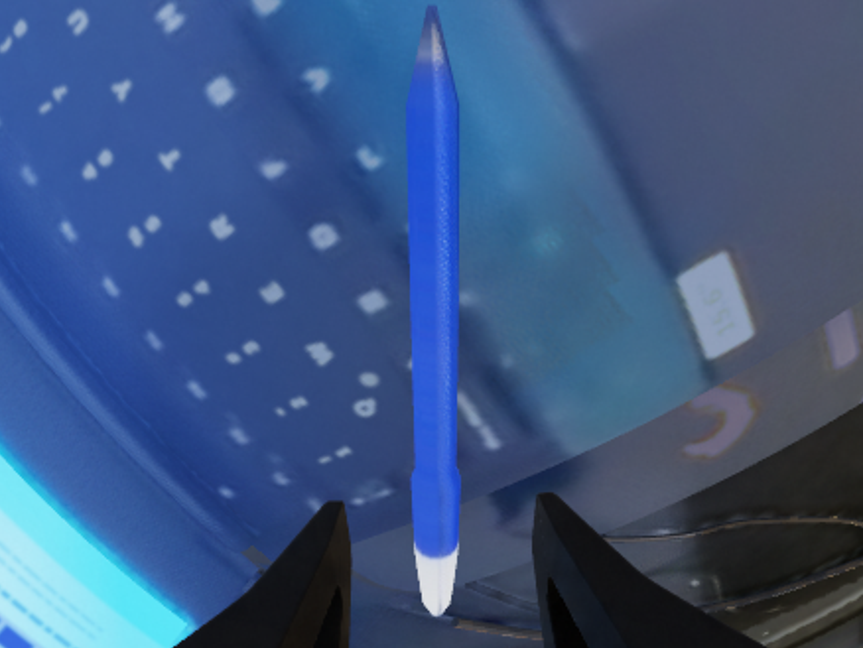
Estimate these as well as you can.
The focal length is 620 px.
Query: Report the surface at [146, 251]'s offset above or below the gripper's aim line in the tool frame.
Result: For the arm to point straight at the surface at [146, 251], its up/down shift in gripper coordinates is 3.5 cm up.
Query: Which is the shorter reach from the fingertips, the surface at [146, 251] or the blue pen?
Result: Weighing the surface at [146, 251] against the blue pen, the one closer to the hand is the blue pen.
